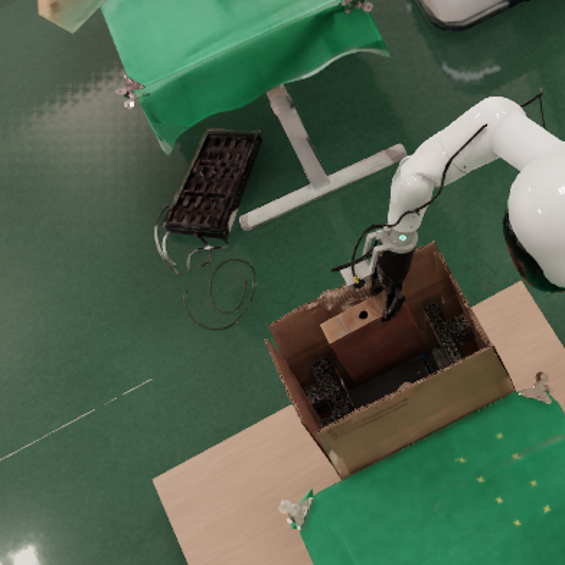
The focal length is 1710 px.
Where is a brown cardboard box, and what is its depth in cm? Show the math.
Position in the image: (395, 343)
Edge pixels: (337, 357), (412, 317)
Apparent span = √((412 − 337)² + (357 − 317)²) = 85 px
Physical span ≈ 18.0 cm
Distance from the camera = focal length × physical span / apparent span = 1710 × 18.0 / 85 = 362.1 cm
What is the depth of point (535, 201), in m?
2.560
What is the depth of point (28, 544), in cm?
454.8
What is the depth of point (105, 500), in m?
4.561
